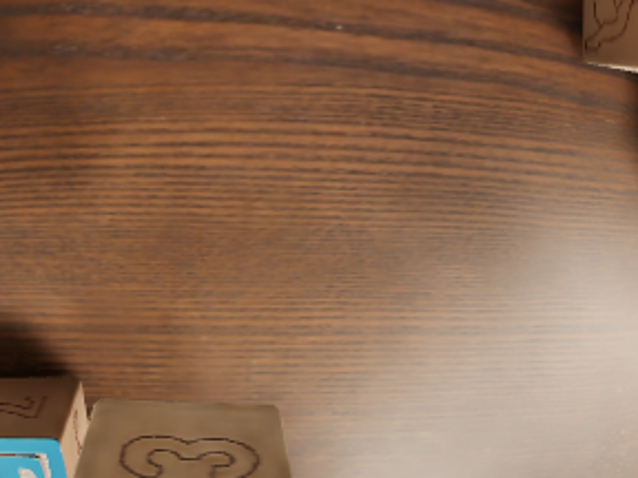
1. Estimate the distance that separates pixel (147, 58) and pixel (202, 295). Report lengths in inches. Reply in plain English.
Looks like 2.4 in.
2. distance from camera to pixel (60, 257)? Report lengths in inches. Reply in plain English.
I'd say 5.7 in.
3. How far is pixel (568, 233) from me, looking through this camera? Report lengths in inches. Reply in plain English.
Its depth is about 6.6 in.
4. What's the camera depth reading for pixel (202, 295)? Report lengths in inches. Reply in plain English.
Its depth is about 6.1 in.
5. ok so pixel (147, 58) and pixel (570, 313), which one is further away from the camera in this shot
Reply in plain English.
The more distant is pixel (570, 313).
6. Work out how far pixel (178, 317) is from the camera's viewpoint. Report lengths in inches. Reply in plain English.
Looks like 6.1 in.
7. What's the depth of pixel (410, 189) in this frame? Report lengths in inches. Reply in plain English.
Depth: 6.1 in.
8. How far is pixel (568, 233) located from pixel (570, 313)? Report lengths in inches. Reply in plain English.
Approximately 1.0 in.
